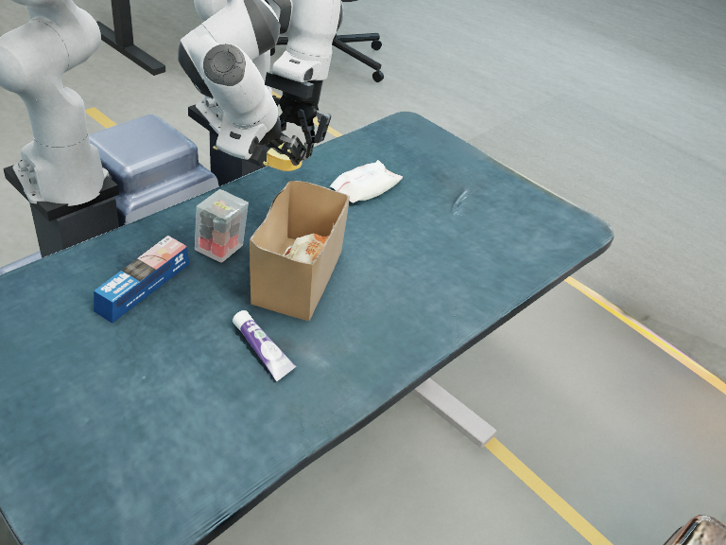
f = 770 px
what's the real distance pixel column 166, row 174 to the white wet wipes pack located at column 368, row 176
Measure in meters. Reply in plain English.

Measured point to point, pixel column 166, row 174 and the white wet wipes pack located at column 368, row 176 are 0.49 m apart.

what's the real distance the cardboard box located at column 298, row 202 to the toothpaste tube located at column 276, row 368
Measure in meters. Reply in plain English.

Measured point to point, the cardboard box located at column 298, row 202 and the toothpaste tube located at column 276, row 368 are 0.40 m apart.

what's the real distance the clear plastic box located at column 225, row 243 to the biscuit box located at column 160, row 260
Measure in meters. Reply in plain English.

Measured point to point, the clear plastic box located at column 225, row 243 and the biscuit box located at column 160, row 260 are 0.14 m apart.

what's the real distance pixel column 179, row 337 to pixel column 405, row 344
Measure in meters. Reply in plain English.

Measured point to point, pixel column 179, row 337 and pixel column 405, row 344 are 0.43 m apart.

